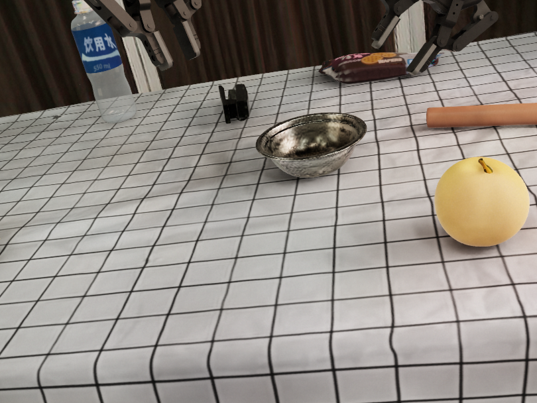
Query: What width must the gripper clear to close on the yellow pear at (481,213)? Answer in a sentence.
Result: The physical width of the yellow pear at (481,213) comes out to 3.0 inches.
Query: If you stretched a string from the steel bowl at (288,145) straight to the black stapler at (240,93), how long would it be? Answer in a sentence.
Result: The real-world distance between the steel bowl at (288,145) and the black stapler at (240,93) is approximately 8.6 inches.
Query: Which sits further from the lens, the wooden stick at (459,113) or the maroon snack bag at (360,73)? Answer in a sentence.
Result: Looking at the maroon snack bag at (360,73) and the wooden stick at (459,113), the one further back is the maroon snack bag.
